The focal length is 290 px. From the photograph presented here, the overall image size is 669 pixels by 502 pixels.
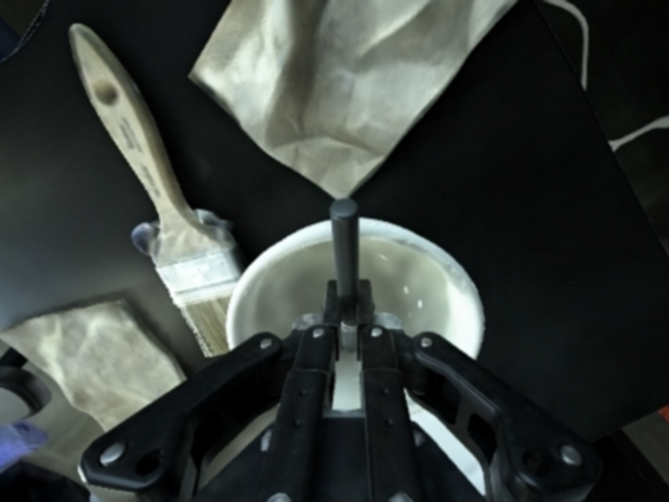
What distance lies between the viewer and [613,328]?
21.7 cm

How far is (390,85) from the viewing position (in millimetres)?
150

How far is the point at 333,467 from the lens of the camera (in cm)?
7.3

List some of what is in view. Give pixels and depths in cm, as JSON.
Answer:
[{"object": "beige cloth", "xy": [110, 381], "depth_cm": 26.2}, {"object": "dark grey pen", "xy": [349, 294], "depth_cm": 12.8}, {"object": "paint brush", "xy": [201, 260], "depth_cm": 19.7}]

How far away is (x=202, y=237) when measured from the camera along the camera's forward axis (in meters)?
0.19

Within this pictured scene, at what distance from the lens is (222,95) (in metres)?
0.15

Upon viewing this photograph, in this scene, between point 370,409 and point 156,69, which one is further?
point 156,69

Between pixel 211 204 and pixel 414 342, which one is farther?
pixel 211 204

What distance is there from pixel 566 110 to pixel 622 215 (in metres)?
0.08

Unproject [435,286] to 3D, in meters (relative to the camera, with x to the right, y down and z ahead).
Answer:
(0.062, 0.022, 0.175)

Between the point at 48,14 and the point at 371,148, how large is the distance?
0.570ft

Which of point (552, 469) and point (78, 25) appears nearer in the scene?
point (552, 469)

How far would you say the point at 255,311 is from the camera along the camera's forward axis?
0.17 m

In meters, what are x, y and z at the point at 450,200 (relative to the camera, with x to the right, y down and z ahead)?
(0.075, -0.033, 0.182)

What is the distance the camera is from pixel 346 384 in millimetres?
199

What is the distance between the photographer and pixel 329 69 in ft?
0.49

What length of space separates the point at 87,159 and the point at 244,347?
0.546ft

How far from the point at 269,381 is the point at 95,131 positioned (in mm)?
177
